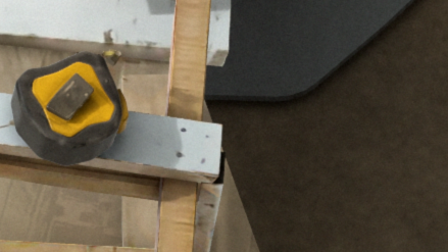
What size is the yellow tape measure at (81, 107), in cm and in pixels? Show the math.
Physical span ≈ 8.7 cm
Edges: (13, 116), (126, 102)
Span in the image = sqrt((126 - 13)^2 + (116 - 102)^2) = 114 px
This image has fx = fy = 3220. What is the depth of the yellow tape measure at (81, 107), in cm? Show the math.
Depth = focal length * physical span / span in the image = 3220 * 8.7 / 114 = 245.7 cm
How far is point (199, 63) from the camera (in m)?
2.558
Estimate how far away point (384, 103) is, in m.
3.658
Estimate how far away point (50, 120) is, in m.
2.446
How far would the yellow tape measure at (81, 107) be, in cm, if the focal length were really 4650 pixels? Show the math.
Depth = focal length * physical span / span in the image = 4650 * 8.7 / 114 = 354.9 cm
